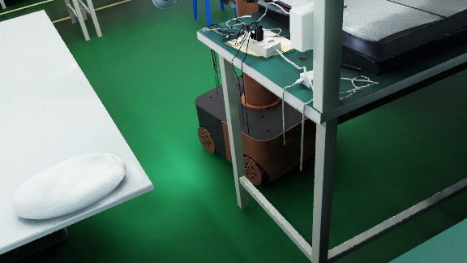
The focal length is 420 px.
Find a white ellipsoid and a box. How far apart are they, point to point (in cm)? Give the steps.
White ellipsoid: at (74, 180), depth ≈ 78.7 cm
Box: at (305, 21), depth ≈ 81.3 cm
Offset across the image ≈ 54.1 cm
Depth offset = 81.3 - 78.7 = 2.6 cm
Straight-line distance = √(offset across the image² + depth offset²) = √(54.1² + 2.6²) = 54.2 cm
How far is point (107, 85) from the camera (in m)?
2.85
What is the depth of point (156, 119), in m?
2.43
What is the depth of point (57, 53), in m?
1.47
